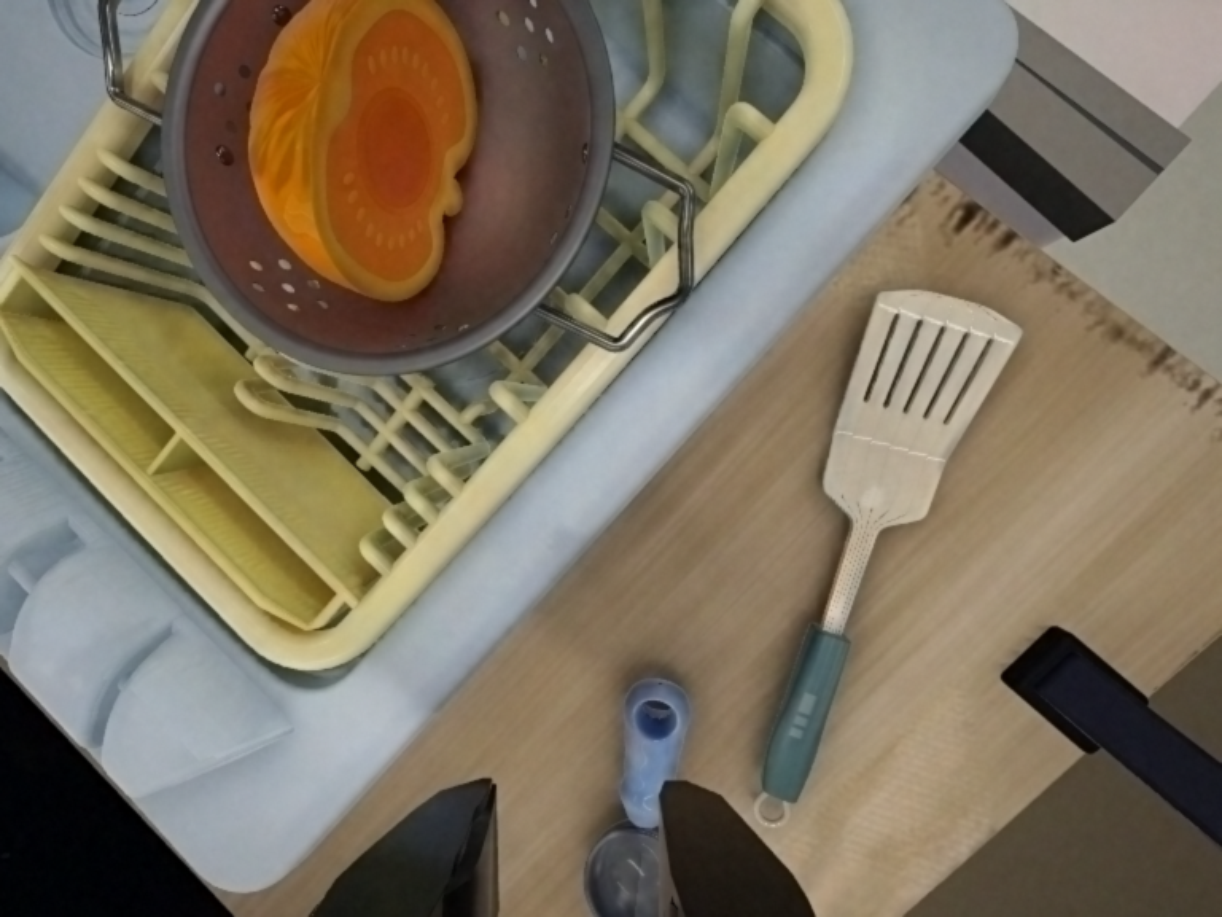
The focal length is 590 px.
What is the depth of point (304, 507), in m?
0.145
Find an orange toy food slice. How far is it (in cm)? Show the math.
Location: (385, 155)
Endpoints: (248, 150), (470, 150)
Apparent span = 470 − 248 = 222 px
Physical span ≈ 5.0 cm
Depth = focal length × physical span / apparent span = 590 × 5.0 / 222 = 13.3 cm
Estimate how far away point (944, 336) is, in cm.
18.2
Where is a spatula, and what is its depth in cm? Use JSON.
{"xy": [891, 484], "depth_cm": 19.5}
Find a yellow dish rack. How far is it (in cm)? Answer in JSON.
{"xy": [212, 507], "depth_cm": 14.5}
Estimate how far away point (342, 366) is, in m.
0.123
